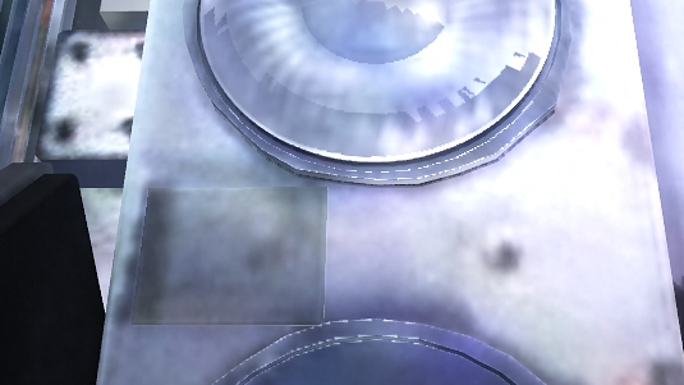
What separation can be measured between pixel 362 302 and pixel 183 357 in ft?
0.066

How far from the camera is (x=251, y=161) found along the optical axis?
3.33 inches

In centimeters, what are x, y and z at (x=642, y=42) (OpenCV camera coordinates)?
(4.3, -2.1, 9.9)

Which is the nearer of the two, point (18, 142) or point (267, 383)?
point (267, 383)

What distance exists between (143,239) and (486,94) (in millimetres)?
43

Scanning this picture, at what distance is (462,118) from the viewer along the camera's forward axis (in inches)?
3.25

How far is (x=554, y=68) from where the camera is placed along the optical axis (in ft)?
0.281

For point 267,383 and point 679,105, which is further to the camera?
point 679,105

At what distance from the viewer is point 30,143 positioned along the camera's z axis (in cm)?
30.6

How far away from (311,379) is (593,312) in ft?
0.102

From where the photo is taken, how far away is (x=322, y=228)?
0.263 ft

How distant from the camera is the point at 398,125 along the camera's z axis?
0.082 meters

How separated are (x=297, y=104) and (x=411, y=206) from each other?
0.059 ft

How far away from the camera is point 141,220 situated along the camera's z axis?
0.271 feet

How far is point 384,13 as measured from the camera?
87 millimetres

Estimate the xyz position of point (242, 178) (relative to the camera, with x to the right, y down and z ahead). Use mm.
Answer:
(-12, -2, 84)

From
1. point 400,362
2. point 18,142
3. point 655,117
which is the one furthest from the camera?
point 18,142

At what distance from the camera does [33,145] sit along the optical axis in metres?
0.306

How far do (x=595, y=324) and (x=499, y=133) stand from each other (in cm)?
2.4

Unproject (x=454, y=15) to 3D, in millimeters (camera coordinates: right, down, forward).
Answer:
(14, -22, 89)

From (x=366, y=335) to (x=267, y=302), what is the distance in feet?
0.038

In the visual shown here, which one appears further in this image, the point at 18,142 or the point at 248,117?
the point at 18,142

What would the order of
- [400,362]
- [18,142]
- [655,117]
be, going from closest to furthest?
1. [400,362]
2. [655,117]
3. [18,142]
